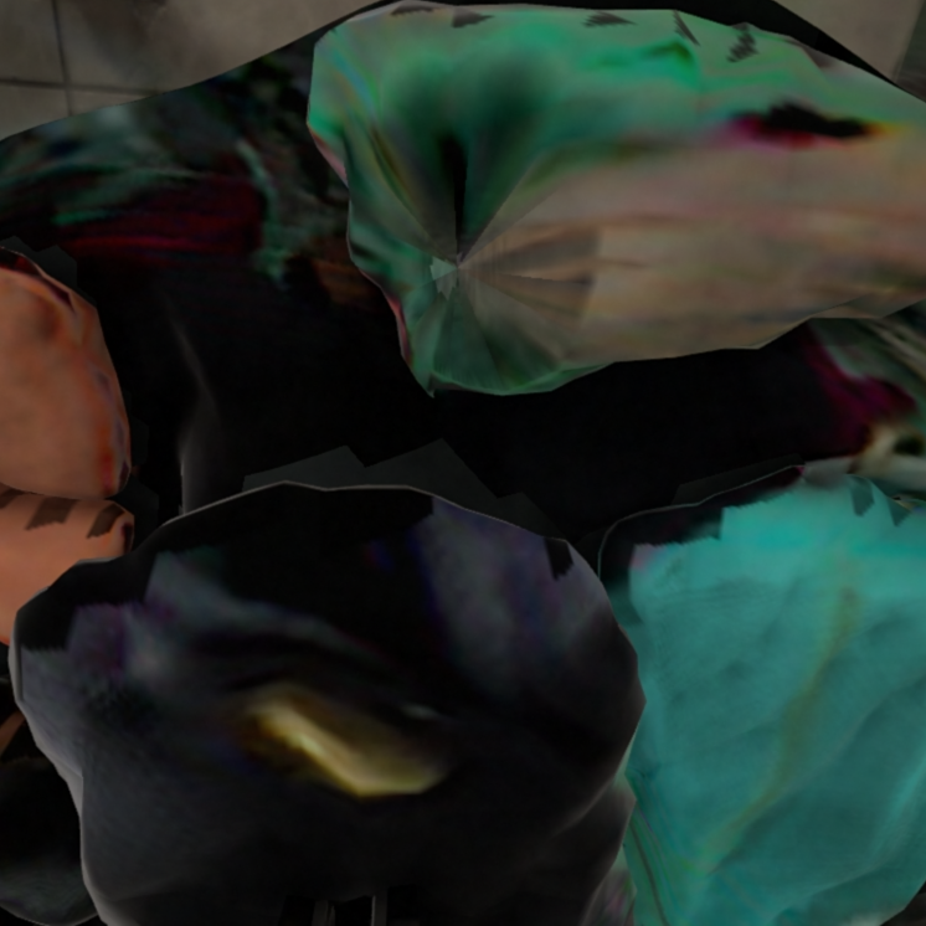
[request] Would you say the orange-brown folded garment seen at (x=9, y=407) is less than 0.062 metres from the gripper's fingertips?
[reply] no
